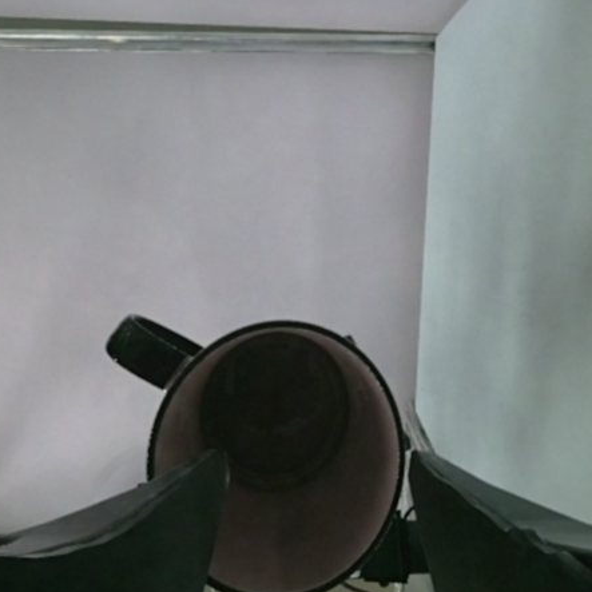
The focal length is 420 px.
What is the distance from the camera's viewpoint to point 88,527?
2.75 inches

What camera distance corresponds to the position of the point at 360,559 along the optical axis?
0.523 ft

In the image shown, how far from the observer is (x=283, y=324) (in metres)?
0.161

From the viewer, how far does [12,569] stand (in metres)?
0.047

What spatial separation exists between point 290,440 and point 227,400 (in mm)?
39

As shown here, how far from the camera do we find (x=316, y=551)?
0.583ft

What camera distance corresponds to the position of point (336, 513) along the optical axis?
7.60 inches

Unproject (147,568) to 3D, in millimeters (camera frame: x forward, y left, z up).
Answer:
(80, 24, -43)

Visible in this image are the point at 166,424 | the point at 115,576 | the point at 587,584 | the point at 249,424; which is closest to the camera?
the point at 587,584

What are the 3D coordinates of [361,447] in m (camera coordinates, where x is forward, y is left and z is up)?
(0.208, -0.032, -0.067)

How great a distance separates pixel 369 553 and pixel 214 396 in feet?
0.354

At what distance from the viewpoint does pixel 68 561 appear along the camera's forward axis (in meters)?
0.057

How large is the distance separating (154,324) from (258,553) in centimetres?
10.1

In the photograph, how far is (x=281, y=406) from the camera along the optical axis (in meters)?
0.237

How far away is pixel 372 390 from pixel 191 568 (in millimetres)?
97

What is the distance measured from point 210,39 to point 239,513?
2.560ft

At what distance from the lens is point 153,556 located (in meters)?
0.082

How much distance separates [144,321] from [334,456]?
4.68 inches

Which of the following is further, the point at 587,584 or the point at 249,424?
the point at 249,424

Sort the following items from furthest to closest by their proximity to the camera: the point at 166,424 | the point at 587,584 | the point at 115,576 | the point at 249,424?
the point at 249,424, the point at 166,424, the point at 115,576, the point at 587,584

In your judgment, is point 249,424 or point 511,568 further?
point 249,424

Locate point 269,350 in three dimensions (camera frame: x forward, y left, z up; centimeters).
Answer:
(23.8, 1.2, -2.7)
